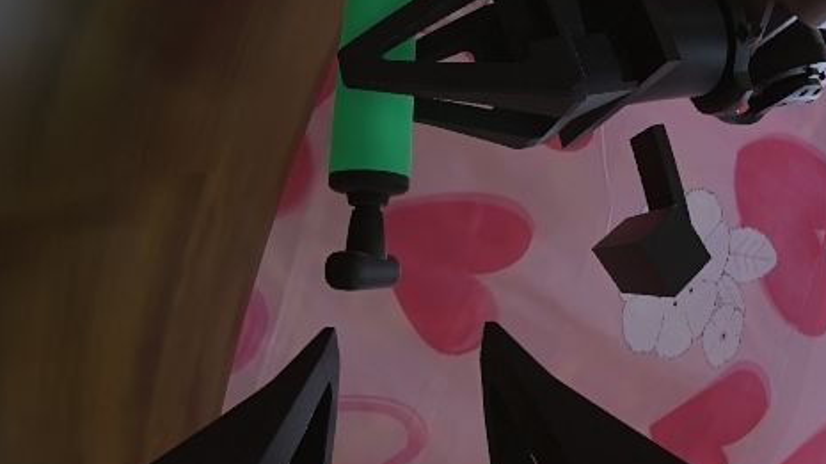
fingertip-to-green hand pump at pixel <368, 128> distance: 7.1 centimetres
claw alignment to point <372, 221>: 1.3 centimetres to the left / 1.2 centimetres up
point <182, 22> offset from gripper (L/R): 10.6 centimetres to the left
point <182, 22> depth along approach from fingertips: 11.2 centimetres
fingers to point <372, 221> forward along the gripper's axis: 4.7 centimetres
